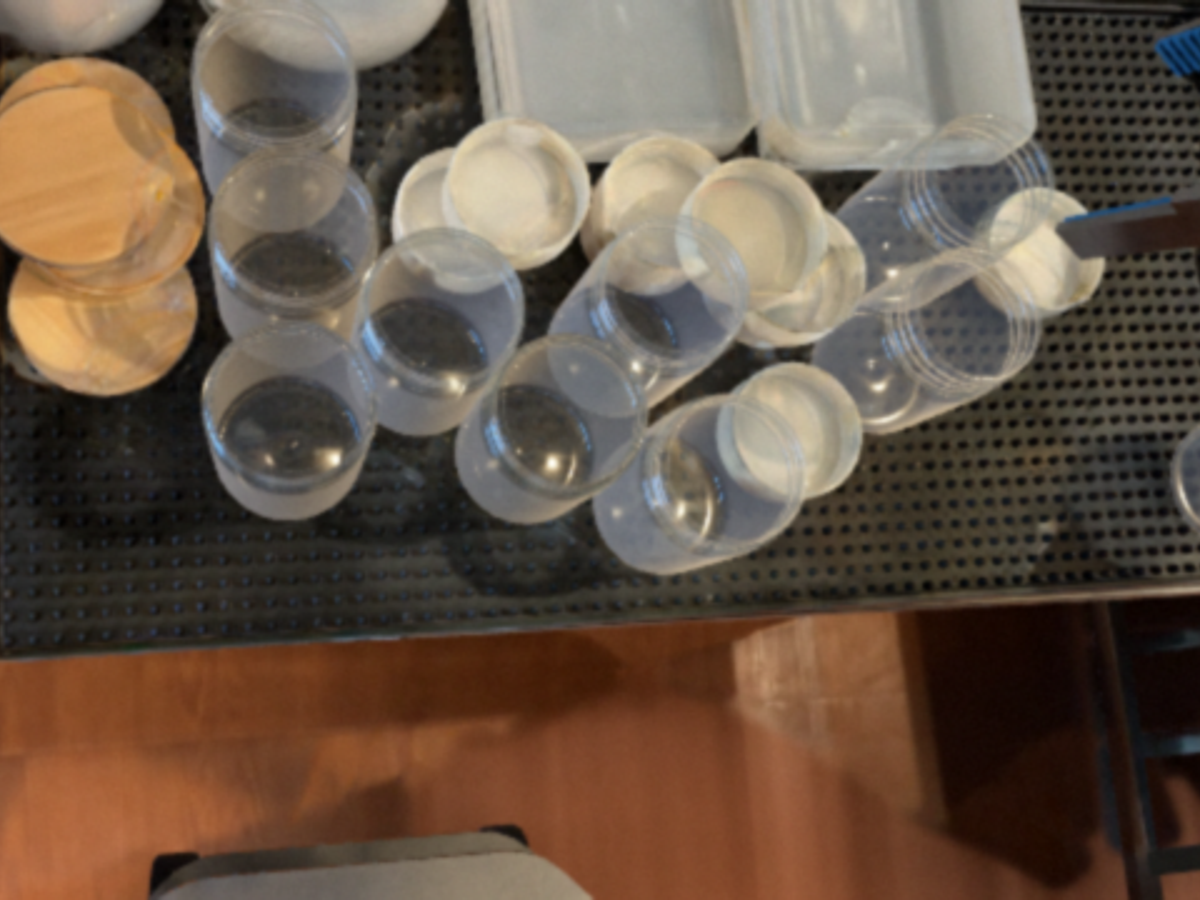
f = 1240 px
Input: Would a ruler show the open clear jar at pixel (x=911, y=348) as wider than 3 centimeters? (yes/no)
Output: Yes.
Input: What is the length of the open clear jar at pixel (x=911, y=348) at its widest or tallest, whichever is longer in cm? Round it. Tell me briefly.
Output: Somewhere around 10 centimeters.
Input: Checking: how far is the tall clear jar at pixel (x=721, y=461) from the open clear jar at pixel (x=911, y=348) in cm? Round it. Tell me briefly.
Output: roughly 10 centimeters
